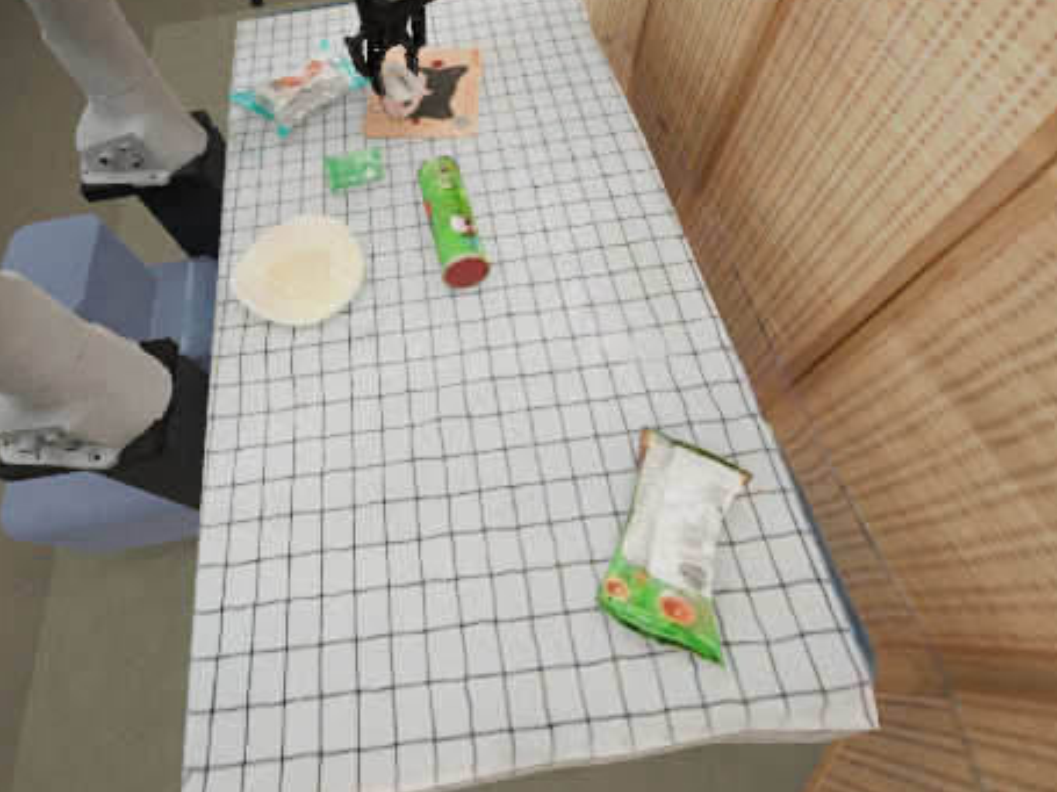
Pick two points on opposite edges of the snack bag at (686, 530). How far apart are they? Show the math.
Real span ≈ 21.2 cm
Edge pixels: (656, 643), (708, 453)
Span in pixels = √((708 - 656)² + (643 - 453)²) = 197 px
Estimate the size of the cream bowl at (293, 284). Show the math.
Real span ≈ 19.0 cm
Edge pixels: (254, 310), (352, 232)
Span in pixels = √((352 - 254)² + (310 - 232)²) = 125 px
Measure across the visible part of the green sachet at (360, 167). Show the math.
Real span ≈ 10.2 cm
Edge pixels: (325, 176), (383, 162)
Span in pixels = √((383 - 325)² + (176 - 162)²) = 60 px
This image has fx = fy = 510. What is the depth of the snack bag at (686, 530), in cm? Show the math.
Depth = focal length × real span / span in pixels = 510 × 21.2 / 197 = 54.9 cm
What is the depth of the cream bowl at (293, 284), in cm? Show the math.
Depth = focal length × real span / span in pixels = 510 × 19.0 / 125 = 77.5 cm
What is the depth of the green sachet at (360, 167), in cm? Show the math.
Depth = focal length × real span / span in pixels = 510 × 10.2 / 60 = 86.7 cm
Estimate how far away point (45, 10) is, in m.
0.653
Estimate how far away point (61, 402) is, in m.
0.568
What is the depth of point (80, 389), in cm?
57.1
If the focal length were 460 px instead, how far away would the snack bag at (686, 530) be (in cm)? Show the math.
Depth = focal length × real span / span in pixels = 460 × 21.2 / 197 = 49.5 cm
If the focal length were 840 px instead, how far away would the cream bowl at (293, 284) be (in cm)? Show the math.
Depth = focal length × real span / span in pixels = 840 × 19.0 / 125 = 127.7 cm
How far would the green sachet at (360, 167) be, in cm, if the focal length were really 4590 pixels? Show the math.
Depth = focal length × real span / span in pixels = 4590 × 10.2 / 60 = 780.3 cm
